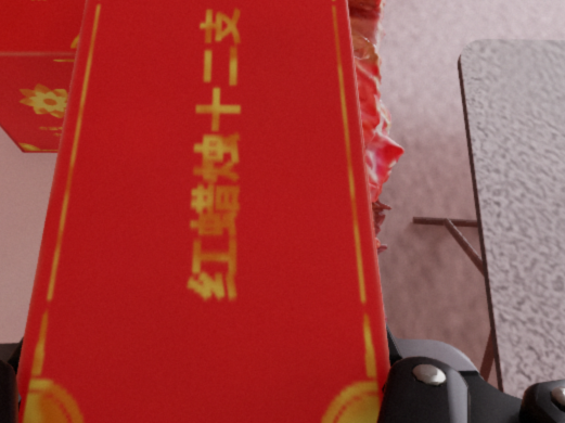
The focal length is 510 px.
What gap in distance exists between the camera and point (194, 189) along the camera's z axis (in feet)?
0.32

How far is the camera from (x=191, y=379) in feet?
0.28

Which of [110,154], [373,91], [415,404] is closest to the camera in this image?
[415,404]

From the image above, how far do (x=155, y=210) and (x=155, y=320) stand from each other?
2.0 centimetres

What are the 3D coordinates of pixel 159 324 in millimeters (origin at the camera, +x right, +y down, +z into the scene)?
(-21, 19, 88)

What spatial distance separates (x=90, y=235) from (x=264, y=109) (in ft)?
0.14

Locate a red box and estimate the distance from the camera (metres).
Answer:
(229, 287), 0.091 metres

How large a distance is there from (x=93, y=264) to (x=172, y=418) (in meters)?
0.03

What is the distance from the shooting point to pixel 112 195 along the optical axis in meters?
0.10

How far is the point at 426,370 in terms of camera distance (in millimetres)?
82

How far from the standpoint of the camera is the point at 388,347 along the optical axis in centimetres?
9.2

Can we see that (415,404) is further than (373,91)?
No

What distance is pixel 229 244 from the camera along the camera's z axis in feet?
0.31

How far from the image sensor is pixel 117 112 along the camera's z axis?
0.10 meters

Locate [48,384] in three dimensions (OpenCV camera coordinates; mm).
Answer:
(-39, 28, 83)

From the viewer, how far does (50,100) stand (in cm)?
20.3

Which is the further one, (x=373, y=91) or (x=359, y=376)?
(x=373, y=91)
